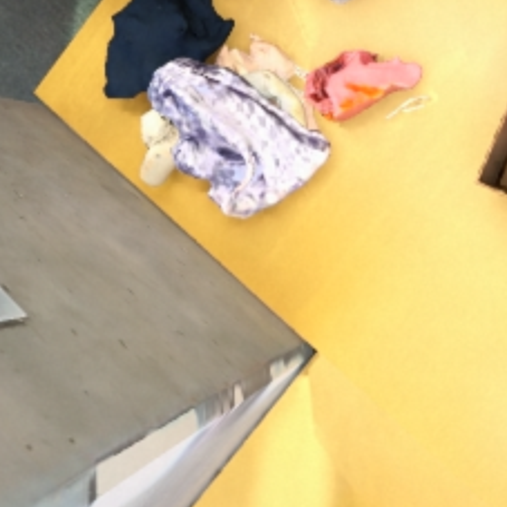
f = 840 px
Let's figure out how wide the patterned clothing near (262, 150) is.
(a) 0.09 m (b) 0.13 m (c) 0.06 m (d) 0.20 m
d
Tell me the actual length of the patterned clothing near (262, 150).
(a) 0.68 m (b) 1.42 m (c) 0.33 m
c
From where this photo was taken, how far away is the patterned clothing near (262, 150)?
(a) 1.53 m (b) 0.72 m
a
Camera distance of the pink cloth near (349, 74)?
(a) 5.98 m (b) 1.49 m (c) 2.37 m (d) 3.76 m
b
